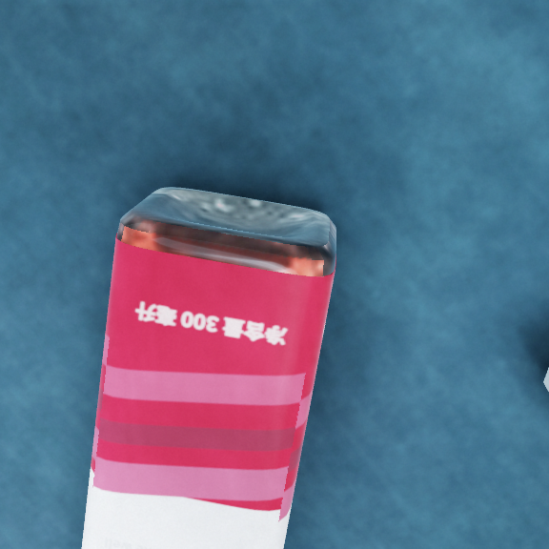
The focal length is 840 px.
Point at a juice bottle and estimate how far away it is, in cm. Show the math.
Pixel: (222, 318)
Edges: (102, 364), (313, 388)
Size in pixels = sqrt((313 - 102)^2 + (388 - 364)^2) = 212 px
Actual size: about 5.5 cm
Depth = focal length * actual size / size in pixels = 840 * 5.5 / 212 = 21.8 cm
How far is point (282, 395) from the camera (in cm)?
21.1
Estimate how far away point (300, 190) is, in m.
0.254
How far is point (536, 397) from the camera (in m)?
0.263
